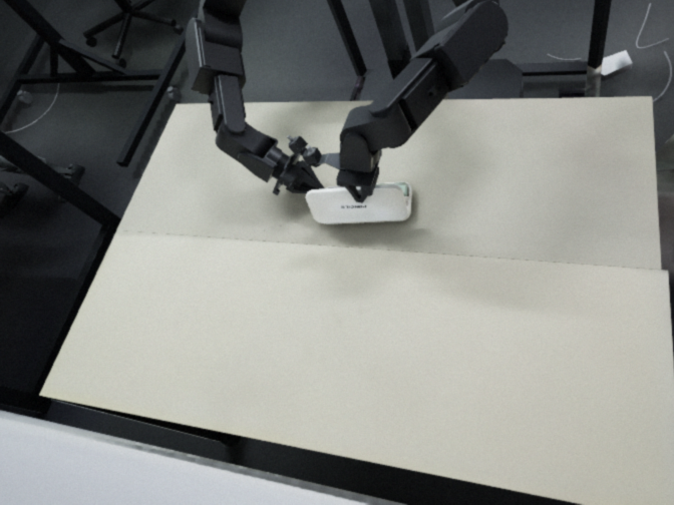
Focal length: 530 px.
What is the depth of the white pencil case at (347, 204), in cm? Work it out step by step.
Actual size ≈ 21.4 cm
Edge pixels: (309, 207), (410, 200)
Size in the image = √((410 − 309)² + (207 − 200)²) = 101 px
Depth = focal length × actual size / size in the image = 530 × 21.4 / 101 = 112.3 cm
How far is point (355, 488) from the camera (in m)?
1.59
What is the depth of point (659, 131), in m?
1.94
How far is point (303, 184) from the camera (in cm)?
116.1
